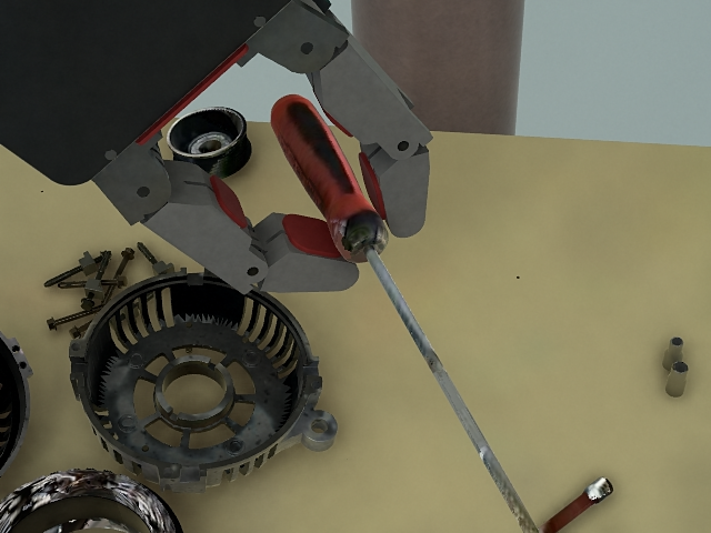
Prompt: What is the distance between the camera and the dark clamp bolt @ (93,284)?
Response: 89.0 centimeters

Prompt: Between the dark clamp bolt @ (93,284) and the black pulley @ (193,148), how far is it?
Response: 14.8 centimeters

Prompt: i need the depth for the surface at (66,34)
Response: 52.8 centimeters

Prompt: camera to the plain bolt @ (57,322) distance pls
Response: 88.3 centimeters

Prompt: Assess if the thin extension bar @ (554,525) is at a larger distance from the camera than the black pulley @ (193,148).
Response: no

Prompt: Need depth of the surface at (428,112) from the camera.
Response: 116.2 centimeters

